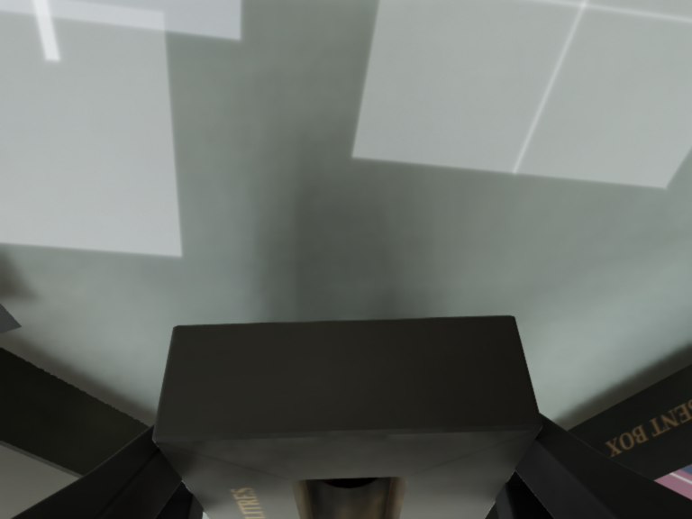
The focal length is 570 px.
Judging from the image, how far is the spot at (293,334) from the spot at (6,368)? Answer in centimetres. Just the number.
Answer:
7.6
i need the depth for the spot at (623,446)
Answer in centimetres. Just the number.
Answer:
14.7
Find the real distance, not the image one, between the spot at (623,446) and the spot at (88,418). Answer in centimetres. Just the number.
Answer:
13.5
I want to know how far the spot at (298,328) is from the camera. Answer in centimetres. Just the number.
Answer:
9.5
